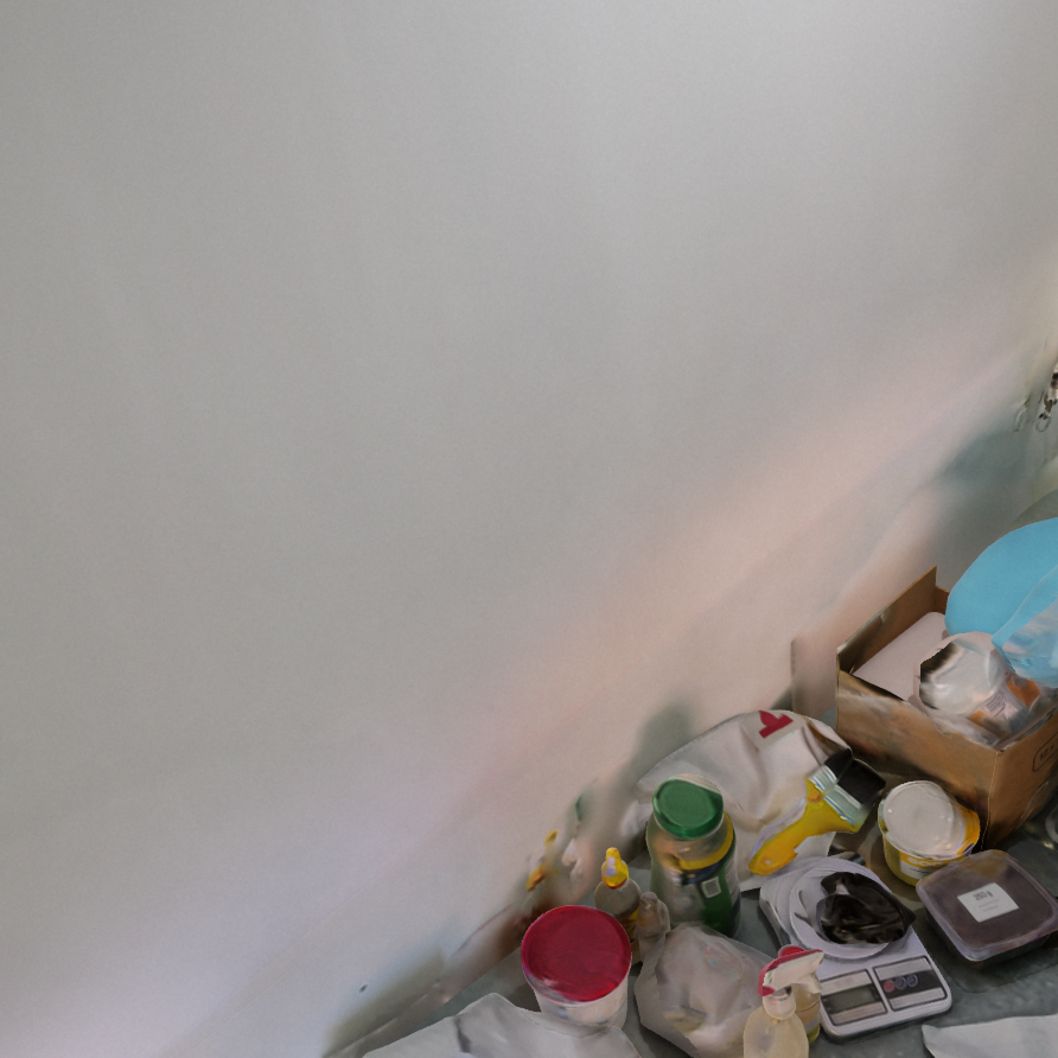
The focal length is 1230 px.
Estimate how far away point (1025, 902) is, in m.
1.527
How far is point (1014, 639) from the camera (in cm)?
153.9
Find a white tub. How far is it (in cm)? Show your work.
Location: (559, 962)
Endpoints: (569, 1022), (580, 905)
Size in the image = √((580 − 569)² + (1022 − 905)²) = 118 px
Actual size ≈ 13.8 cm
Distance from the camera = focal length × actual size ÷ size in the image = 1230 × 13.8 ÷ 118 = 143.8 cm
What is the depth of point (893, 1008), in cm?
148.4
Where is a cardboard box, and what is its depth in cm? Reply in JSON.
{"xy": [989, 781], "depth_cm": 157.8}
